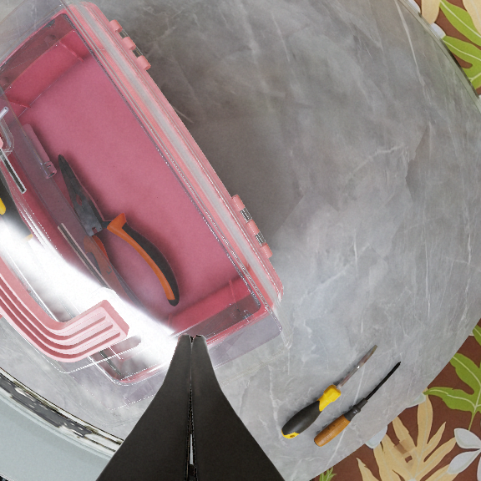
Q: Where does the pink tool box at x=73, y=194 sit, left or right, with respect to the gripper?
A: Left
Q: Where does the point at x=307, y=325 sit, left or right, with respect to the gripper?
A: Right
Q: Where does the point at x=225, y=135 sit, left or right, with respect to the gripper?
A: Right
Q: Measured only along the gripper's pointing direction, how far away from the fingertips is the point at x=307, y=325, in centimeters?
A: 11.0 cm
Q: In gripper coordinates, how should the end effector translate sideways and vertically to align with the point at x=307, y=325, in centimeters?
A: 12.1 cm right and 13.0 cm down
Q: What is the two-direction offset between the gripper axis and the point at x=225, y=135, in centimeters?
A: 2.8 cm right and 5.0 cm up
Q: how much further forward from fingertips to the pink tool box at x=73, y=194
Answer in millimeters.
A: 30 mm
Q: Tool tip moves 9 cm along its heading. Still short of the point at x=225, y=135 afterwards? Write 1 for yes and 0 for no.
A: 1
